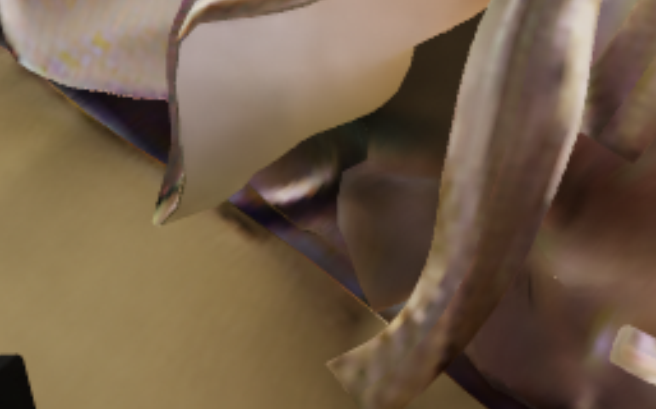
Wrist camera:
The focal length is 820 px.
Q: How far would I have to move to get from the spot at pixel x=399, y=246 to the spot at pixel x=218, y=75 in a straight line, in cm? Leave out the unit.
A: 7.2
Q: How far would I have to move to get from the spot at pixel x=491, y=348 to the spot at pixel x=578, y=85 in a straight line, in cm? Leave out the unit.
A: 7.0
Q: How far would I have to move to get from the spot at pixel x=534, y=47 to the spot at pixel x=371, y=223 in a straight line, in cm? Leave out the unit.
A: 7.0
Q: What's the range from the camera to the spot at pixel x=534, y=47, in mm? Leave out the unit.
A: 132
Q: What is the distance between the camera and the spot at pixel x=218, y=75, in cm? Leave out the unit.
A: 14.1
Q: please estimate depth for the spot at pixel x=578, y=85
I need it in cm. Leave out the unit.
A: 13.0
